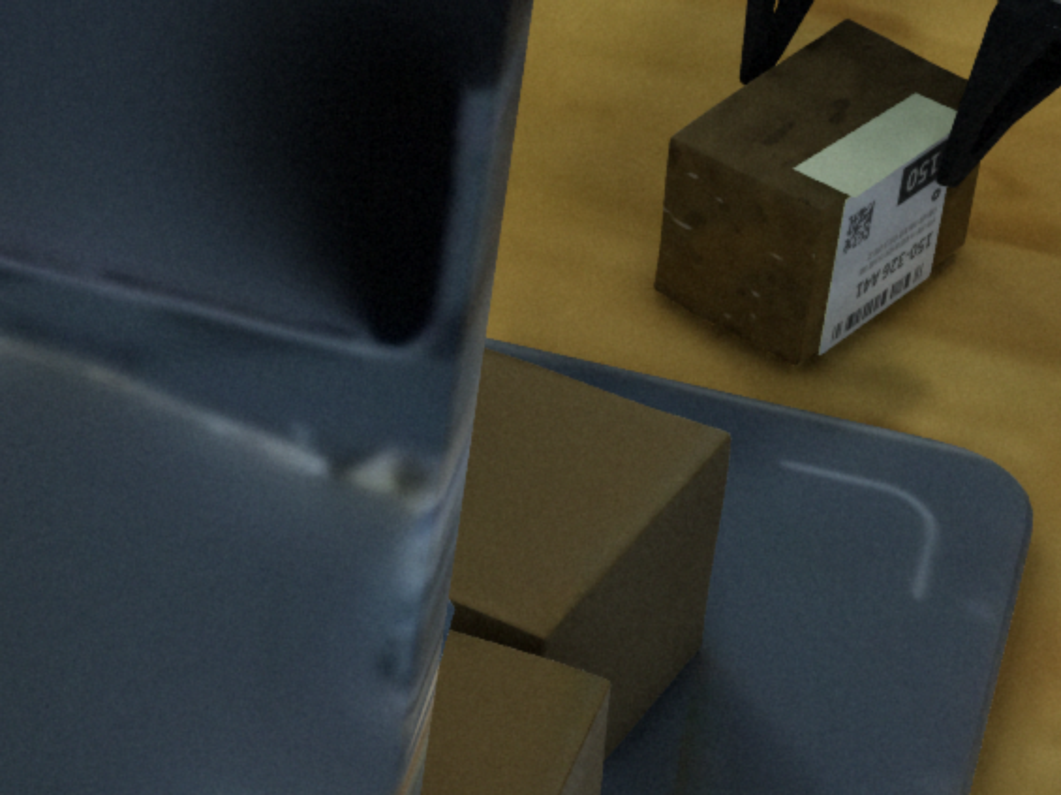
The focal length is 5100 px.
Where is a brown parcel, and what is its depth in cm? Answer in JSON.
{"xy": [821, 156], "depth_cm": 190.9}
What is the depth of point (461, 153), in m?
1.292
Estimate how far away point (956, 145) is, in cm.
191.8
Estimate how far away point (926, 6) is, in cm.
215.3
